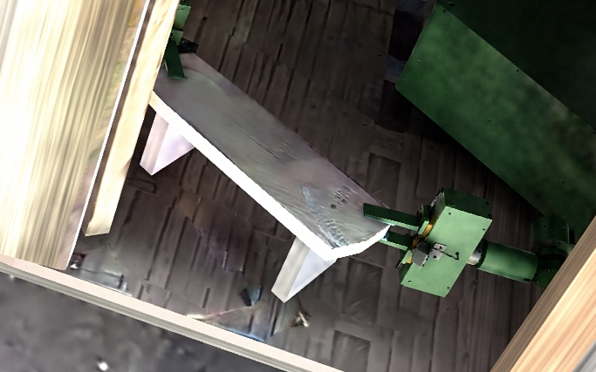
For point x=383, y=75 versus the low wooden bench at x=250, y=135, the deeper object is point x=383, y=75.
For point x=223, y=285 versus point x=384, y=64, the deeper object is point x=384, y=64.
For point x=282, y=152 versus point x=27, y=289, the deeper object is point x=27, y=289.
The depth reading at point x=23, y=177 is 179 centimetres.
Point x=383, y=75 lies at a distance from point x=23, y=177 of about 86 centimetres.
